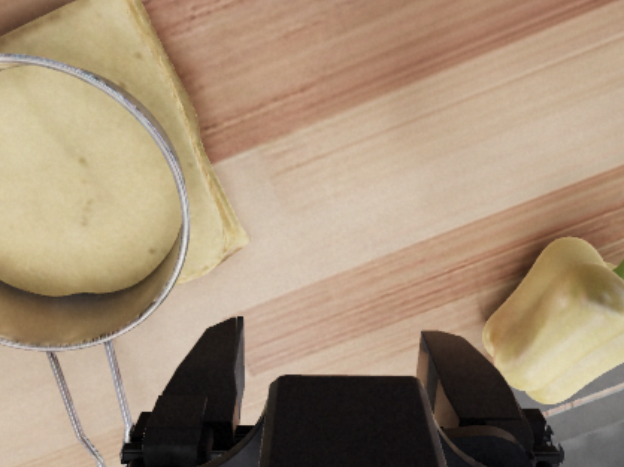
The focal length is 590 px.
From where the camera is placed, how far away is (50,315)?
0.222 m

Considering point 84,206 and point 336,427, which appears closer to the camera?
point 336,427

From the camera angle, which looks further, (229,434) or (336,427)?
(229,434)

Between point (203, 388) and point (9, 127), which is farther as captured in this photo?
point (9, 127)

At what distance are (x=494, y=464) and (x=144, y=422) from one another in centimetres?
8.0

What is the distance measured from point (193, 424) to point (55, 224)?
121 mm

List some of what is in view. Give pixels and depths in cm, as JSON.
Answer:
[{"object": "yellow bell pepper", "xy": [565, 340], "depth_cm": 21.4}]

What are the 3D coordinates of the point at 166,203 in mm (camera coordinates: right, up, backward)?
(-54, 11, -218)

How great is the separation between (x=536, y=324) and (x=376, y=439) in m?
0.149

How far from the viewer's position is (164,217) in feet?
0.722

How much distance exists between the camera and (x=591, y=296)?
0.675 ft

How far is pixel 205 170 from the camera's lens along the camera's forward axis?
22.0cm

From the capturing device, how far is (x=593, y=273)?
20.9 cm

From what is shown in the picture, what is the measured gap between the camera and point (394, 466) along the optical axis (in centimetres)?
8.5

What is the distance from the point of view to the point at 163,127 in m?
0.208

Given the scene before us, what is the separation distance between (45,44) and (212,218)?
81 mm

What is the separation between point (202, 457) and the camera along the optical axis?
12.7 cm

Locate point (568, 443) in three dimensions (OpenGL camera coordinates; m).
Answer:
(0.222, -0.183, -0.512)
